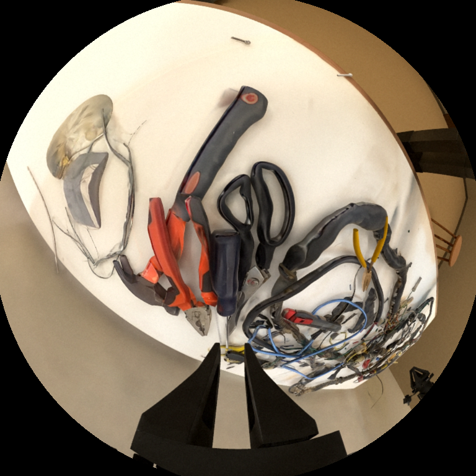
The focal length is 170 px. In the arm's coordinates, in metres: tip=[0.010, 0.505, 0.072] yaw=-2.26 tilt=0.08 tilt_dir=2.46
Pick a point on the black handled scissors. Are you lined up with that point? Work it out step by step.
Black handled scissors: at (259, 275)
Where the gripper would land: (234, 286)
Error right in the picture ≈ 0.029 m
Error up in the picture ≈ 0.003 m
Picture right, in the arm's axes = (cos(yaw), sin(yaw)) = (cos(-2.26), sin(-2.26)) = (-0.636, -0.772)
Picture up, in the arm's axes = (-sin(yaw), cos(yaw)) = (0.772, -0.636)
Move = error right × picture right + error up × picture up = 0.029 × (-0.636, -0.772) + 0.003 × (0.772, -0.636) = (-0.016, -0.024) m
Goal = tip + move = (0.010, 0.505) + (-0.016, -0.024) = (-0.006, 0.481) m
Distance to move = √((-0.016)² + (-0.024)²) = 0.029 m
Lined up (within 0.02 m)? 0.029 ≥ 0.02, so no
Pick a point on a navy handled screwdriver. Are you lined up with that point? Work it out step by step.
Navy handled screwdriver: at (229, 261)
Where the gripper would land: (234, 286)
Error right in the picture ≈ -0.005 m
Error up in the picture ≈ 0.032 m
Picture right, in the arm's axes = (cos(yaw), sin(yaw)) = (cos(-2.26), sin(-2.26)) = (-0.636, -0.772)
Picture up, in the arm's axes = (-sin(yaw), cos(yaw)) = (0.772, -0.636)
Move = error right × picture right + error up × picture up = -0.005 × (-0.636, -0.772) + 0.032 × (0.772, -0.636) = (0.028, -0.016) m
Goal = tip + move = (0.010, 0.505) + (0.028, -0.016) = (0.038, 0.489) m
Distance to move = √(0.028² + (-0.016)²) = 0.032 m
Lined up (within 0.02 m)? 0.032 ≥ 0.02, so no
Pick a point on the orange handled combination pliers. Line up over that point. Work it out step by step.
Orange handled combination pliers: at (199, 308)
Where the gripper would land: (234, 286)
Error right in the picture ≈ -0.046 m
Error up in the picture ≈ -0.045 m
Picture right, in the arm's axes = (cos(yaw), sin(yaw)) = (cos(-2.26), sin(-2.26)) = (-0.636, -0.772)
Picture up, in the arm's axes = (-sin(yaw), cos(yaw)) = (0.772, -0.636)
Move = error right × picture right + error up × picture up = -0.046 × (-0.636, -0.772) + (-0.045) × (0.772, -0.636) = (-0.005, 0.064) m
Goal = tip + move = (0.010, 0.505) + (-0.005, 0.064) = (0.005, 0.569) m
Distance to move = √((-0.005)² + 0.064²) = 0.064 m
Lined up before moving (within 0.02 m)? 0.064 ≥ 0.02, so no
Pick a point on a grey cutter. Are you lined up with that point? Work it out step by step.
Grey cutter: at (298, 320)
Where the gripper would land: (234, 286)
Error right in the picture ≈ 0.091 m
Error up in the picture ≈ -0.073 m
Picture right, in the arm's axes = (cos(yaw), sin(yaw)) = (cos(-2.26), sin(-2.26)) = (-0.636, -0.772)
Picture up, in the arm's axes = (-sin(yaw), cos(yaw)) = (0.772, -0.636)
Move = error right × picture right + error up × picture up = 0.091 × (-0.636, -0.772) + (-0.073) × (0.772, -0.636) = (-0.114, -0.024) m
Goal = tip + move = (0.010, 0.505) + (-0.114, -0.024) = (-0.104, 0.481) m
Distance to move = √((-0.114)² + (-0.024)²) = 0.116 m
Lined up (within 0.02 m)? 0.116 ≥ 0.02, so no
